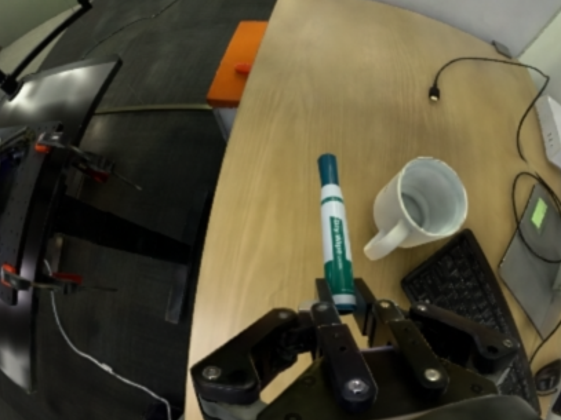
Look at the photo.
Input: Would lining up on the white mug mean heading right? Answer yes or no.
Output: yes
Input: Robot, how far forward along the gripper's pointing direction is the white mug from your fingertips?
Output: ~17.9 cm
